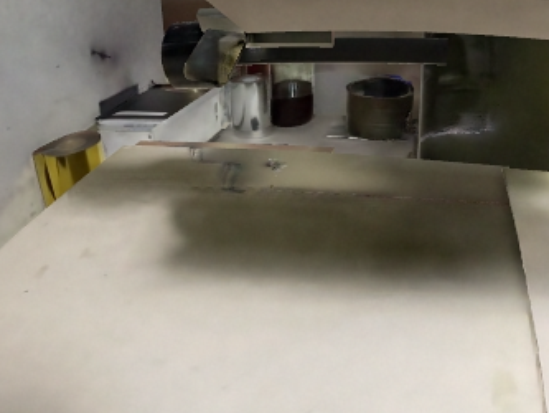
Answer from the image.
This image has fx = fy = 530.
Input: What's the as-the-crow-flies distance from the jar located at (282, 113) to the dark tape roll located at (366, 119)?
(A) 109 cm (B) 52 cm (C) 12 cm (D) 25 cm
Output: C
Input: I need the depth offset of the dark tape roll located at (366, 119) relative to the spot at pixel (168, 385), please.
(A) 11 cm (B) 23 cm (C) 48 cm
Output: C
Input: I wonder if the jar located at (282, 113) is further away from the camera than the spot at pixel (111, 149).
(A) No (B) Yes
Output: B
